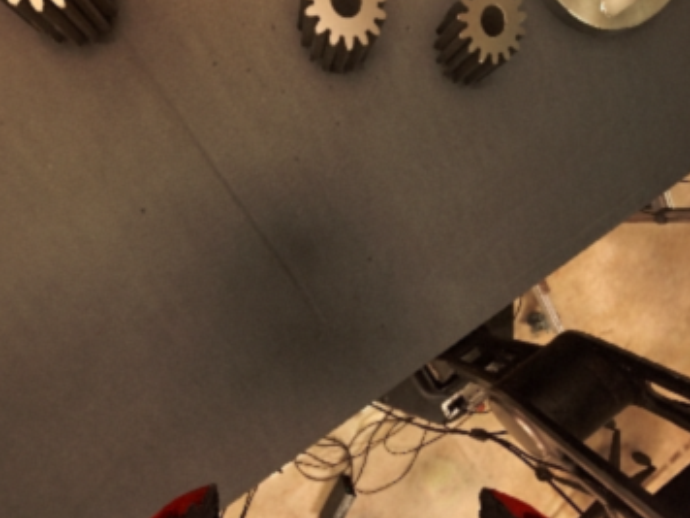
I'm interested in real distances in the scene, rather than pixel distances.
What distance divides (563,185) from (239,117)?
0.223 metres

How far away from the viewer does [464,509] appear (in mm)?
1371

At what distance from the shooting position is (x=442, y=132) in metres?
0.196

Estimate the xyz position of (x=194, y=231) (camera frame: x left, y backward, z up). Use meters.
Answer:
(0.085, -0.167, 0.014)

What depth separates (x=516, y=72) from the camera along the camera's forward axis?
204 millimetres

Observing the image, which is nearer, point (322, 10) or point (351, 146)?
point (322, 10)

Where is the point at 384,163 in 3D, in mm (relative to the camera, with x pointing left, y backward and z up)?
(-24, -189, 58)

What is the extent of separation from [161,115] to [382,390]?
0.697 feet

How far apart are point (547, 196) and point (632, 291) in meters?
1.778

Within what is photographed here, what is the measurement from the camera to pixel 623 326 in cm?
147.8

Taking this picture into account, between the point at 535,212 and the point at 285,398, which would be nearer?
the point at 285,398

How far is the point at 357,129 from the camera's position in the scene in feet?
0.600

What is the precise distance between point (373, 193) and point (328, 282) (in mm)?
62

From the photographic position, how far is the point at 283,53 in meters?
0.170

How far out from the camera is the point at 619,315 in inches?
57.62

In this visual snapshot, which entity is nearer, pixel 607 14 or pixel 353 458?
pixel 607 14

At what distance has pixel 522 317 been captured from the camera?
1331mm
